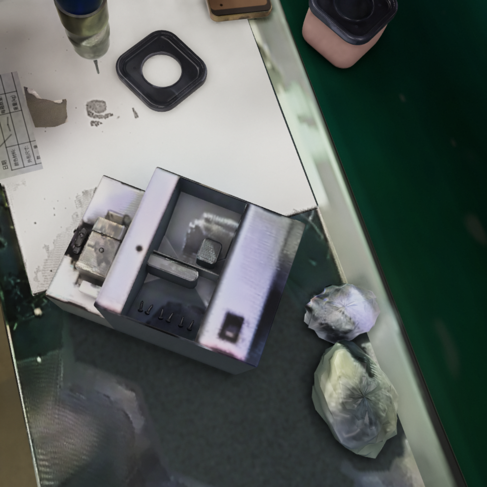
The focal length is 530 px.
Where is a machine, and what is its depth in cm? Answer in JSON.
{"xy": [237, 264], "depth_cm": 42.0}
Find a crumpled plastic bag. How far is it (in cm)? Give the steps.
Location: (358, 399)
Endpoints: (323, 352), (385, 443)
Span in pixels = sqrt((385 - 323)**2 + (443 - 352)**2) = 110 px
Real span ~ 10.4 cm
Depth = focal length * real span / span in pixels = 530 * 10.4 / 110 = 50.1 cm
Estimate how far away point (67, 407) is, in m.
0.512
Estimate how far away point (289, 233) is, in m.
0.433
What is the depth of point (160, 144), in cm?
60.1
